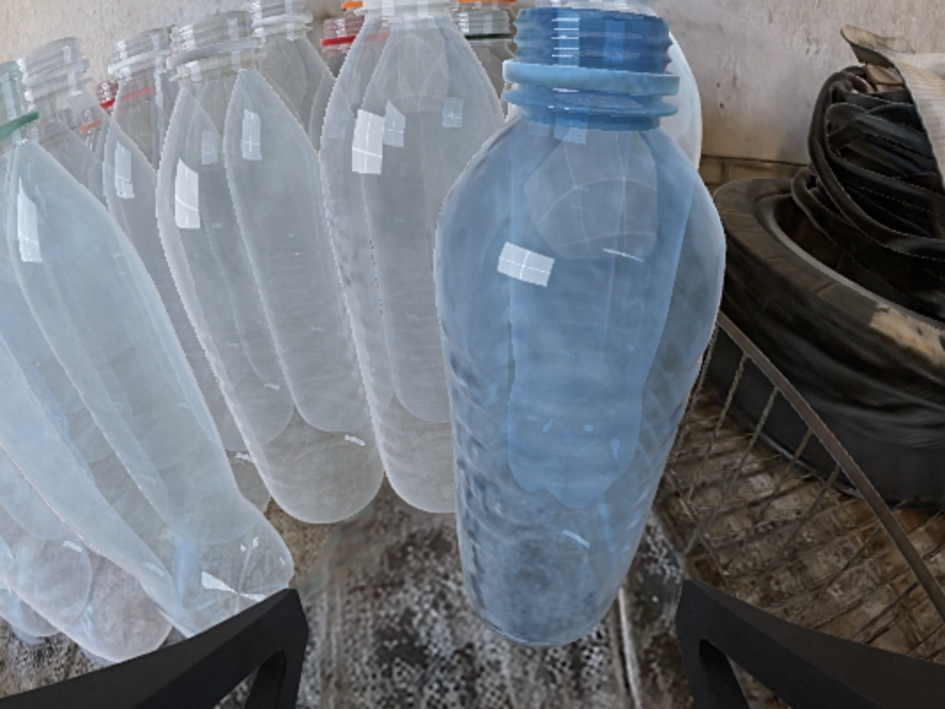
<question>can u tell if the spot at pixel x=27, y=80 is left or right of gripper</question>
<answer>left</answer>
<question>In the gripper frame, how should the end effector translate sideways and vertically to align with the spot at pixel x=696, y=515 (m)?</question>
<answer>right: 0.104 / down: 0.049</answer>
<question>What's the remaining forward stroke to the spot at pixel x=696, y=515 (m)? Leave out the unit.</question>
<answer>0.111</answer>
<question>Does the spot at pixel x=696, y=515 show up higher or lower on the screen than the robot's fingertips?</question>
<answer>higher</answer>
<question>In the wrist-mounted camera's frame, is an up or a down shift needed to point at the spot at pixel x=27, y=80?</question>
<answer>up</answer>
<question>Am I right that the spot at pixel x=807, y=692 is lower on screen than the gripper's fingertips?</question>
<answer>yes</answer>
